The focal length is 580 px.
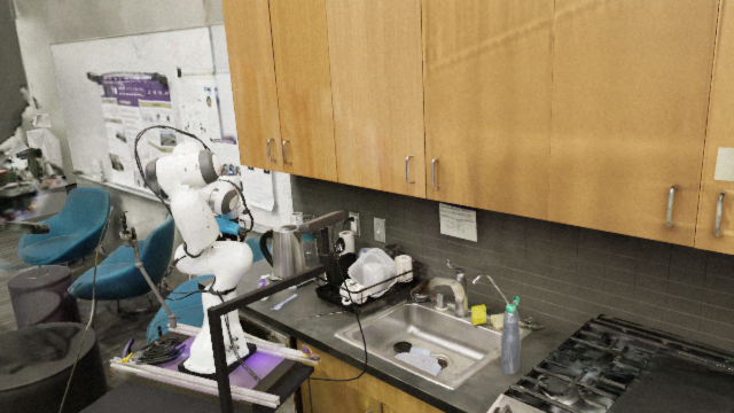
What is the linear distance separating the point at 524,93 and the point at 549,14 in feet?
0.729

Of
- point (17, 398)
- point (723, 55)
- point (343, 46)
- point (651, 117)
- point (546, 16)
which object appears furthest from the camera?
point (17, 398)

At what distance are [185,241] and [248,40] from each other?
1111mm

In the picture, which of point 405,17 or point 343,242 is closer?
point 405,17

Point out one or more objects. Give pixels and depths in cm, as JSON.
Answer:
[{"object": "clear plastic container", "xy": [377, 266], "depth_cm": 232.7}, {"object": "silver electric kettle", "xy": [290, 258], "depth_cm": 264.1}, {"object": "cabinet door", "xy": [306, 23], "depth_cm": 223.1}]

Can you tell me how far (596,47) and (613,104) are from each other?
0.501ft

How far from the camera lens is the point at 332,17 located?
2127 mm

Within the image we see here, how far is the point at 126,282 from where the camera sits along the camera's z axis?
3817mm

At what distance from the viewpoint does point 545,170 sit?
65.44 inches

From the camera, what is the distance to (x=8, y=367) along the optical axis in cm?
292.7

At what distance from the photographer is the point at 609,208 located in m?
1.555

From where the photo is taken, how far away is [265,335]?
2356 millimetres

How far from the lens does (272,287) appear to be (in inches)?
64.86

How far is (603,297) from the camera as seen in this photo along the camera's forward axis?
1.946 metres

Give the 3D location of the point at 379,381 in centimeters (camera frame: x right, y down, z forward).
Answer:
(4.1, 59.3, 195.5)

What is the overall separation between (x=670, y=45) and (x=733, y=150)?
0.284 m

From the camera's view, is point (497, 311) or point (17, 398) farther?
point (17, 398)

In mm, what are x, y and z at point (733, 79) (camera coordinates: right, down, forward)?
(818, -283, 1287)
